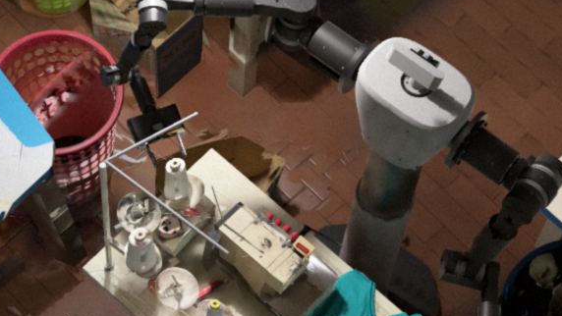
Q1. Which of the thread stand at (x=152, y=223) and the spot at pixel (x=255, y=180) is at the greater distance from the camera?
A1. The spot at pixel (x=255, y=180)

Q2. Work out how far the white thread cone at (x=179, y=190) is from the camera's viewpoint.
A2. About 450 centimeters

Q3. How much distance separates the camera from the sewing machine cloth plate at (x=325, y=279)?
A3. About 462 centimeters

